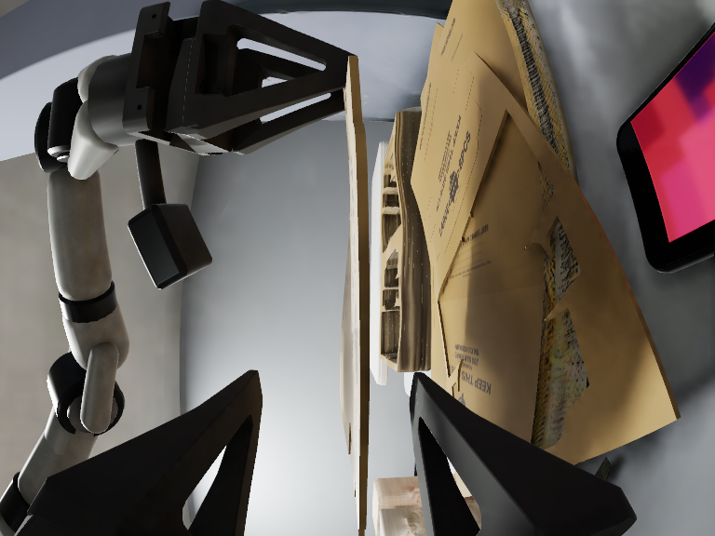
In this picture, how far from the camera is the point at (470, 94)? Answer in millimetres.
About 315 millimeters

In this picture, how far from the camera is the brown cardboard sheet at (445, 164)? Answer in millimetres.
About 413 millimeters

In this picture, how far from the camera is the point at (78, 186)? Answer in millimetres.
About 229 millimeters

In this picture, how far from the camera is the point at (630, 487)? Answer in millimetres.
About 123 millimeters

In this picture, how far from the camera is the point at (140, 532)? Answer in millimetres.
About 35 millimeters

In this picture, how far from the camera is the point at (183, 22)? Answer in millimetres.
About 133 millimeters

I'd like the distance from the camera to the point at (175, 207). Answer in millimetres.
About 178 millimeters

